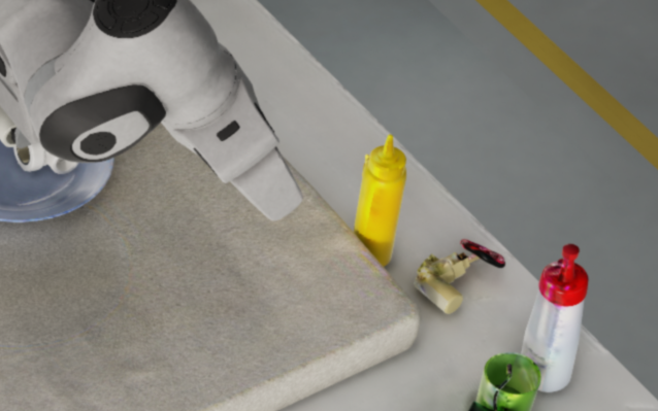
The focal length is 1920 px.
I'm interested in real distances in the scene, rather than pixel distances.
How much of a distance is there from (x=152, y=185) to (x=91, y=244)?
111 mm

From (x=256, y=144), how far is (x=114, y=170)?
16.82 inches

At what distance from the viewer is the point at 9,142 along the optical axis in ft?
6.523

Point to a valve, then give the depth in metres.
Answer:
(426, 281), 2.060 metres

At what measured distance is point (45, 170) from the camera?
2075mm

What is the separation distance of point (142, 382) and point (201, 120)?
12.40 inches

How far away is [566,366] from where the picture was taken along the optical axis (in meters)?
1.970

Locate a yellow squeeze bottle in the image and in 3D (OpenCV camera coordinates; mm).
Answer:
[368, 219], at (42, 15, 2047)

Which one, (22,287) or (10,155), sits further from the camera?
(10,155)

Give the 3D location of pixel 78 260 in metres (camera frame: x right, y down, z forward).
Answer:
(-0.260, 0.057, 1.991)

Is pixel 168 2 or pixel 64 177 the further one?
pixel 64 177

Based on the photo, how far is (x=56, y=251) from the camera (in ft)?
6.549

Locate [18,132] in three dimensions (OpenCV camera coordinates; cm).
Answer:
(-31.7, -7.5, 195.5)

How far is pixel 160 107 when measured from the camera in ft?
5.478

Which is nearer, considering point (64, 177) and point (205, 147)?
point (205, 147)

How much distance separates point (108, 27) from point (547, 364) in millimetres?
620

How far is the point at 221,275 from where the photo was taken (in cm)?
199.7

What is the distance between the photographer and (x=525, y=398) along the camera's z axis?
6.303 feet

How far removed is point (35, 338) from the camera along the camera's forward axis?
6.262ft
